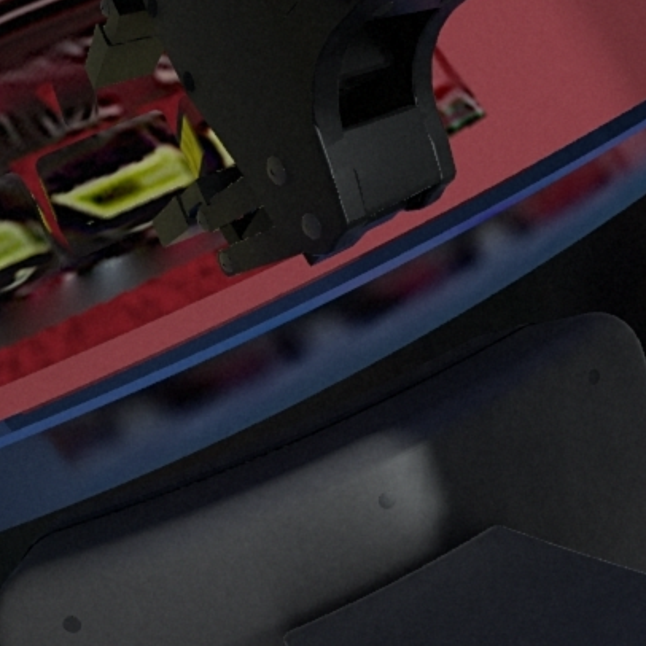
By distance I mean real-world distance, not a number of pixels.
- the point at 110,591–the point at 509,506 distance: 27.1 centimetres
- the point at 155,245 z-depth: 17.8 centimetres
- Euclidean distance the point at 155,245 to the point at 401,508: 28.4 centimetres
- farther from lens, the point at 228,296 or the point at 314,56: the point at 228,296
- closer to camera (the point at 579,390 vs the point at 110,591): the point at 110,591
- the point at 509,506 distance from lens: 41.9 centimetres
